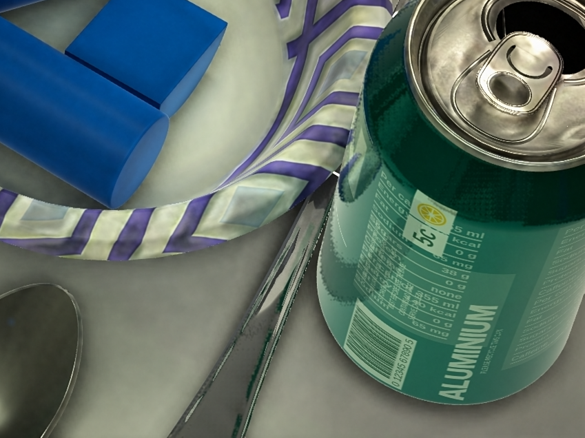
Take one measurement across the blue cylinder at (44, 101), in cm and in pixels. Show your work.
Physical size: about 2.8 cm
Edges: (15, 151), (71, 57)
Size in pixels = sqrt((71 - 15)^2 + (151 - 57)^2) = 109 px
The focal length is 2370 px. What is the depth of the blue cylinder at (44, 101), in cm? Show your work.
Depth = focal length * physical size / size in pixels = 2370 * 2.8 / 109 = 60.9 cm
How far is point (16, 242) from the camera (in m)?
0.579
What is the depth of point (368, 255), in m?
0.554
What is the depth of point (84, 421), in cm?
59.5
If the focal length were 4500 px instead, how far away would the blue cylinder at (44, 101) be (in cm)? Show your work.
Depth = focal length * physical size / size in pixels = 4500 * 2.8 / 109 = 115.6 cm
